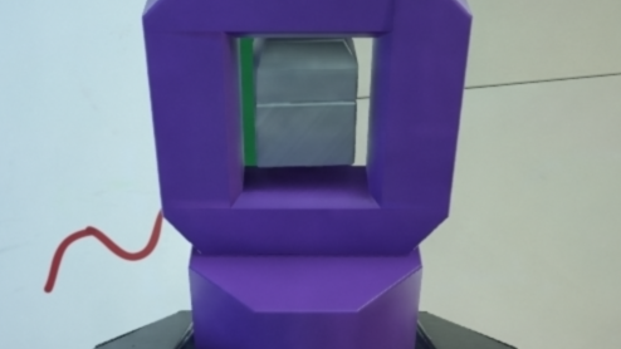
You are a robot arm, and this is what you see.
Query: Which is farther away in this picture, the spot at pixel (28,239) or the spot at pixel (243,340)?
Options: the spot at pixel (28,239) | the spot at pixel (243,340)
Result: the spot at pixel (28,239)
Query: Can you tell how far the spot at pixel (199,88) is from the camera?
Options: 7.0 centimetres | 14.1 centimetres | 1.7 centimetres | 3.5 centimetres
Result: 7.0 centimetres
Query: Distance from the spot at pixel (478,348) to the spot at pixel (243,340)?
Options: 1.0 centimetres | 0.5 centimetres | 2.1 centimetres
Result: 2.1 centimetres
Query: The spot at pixel (478,348) is how far from the camera?
Options: 4.7 centimetres | 8.2 centimetres | 14.4 centimetres
Result: 8.2 centimetres
Query: Are the camera and the spot at pixel (219,210) separated by more than 3 centimetres?
Options: No | Yes
Result: Yes
